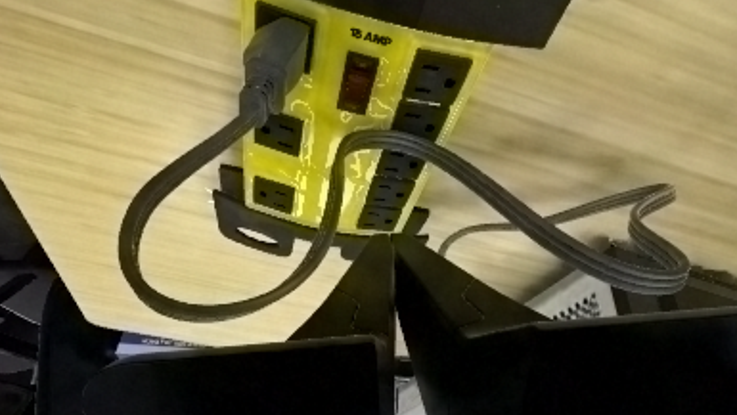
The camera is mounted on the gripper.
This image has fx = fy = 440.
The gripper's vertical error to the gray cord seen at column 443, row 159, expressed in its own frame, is 1.4 cm down.
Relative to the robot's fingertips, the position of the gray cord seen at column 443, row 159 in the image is higher.
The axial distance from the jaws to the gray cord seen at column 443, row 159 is 11.5 cm.
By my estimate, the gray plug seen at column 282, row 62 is 17.9 cm from the camera.
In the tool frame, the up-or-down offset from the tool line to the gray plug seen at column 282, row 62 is 3.4 cm up.
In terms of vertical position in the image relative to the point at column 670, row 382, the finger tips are further up.
